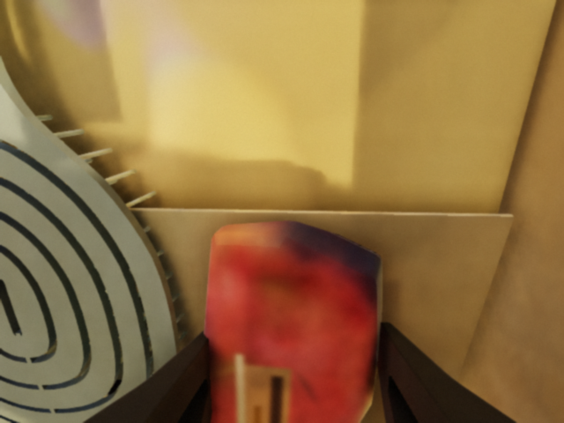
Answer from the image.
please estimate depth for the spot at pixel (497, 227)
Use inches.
Maybe 4.0 in.
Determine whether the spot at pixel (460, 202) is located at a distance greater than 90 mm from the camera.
yes
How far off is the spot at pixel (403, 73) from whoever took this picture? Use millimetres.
97 mm from the camera.
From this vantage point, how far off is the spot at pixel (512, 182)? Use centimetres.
10.8 cm or so.
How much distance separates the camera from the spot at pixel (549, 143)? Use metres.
About 0.093 m.
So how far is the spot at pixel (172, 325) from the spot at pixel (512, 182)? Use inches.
roughly 4.4 in
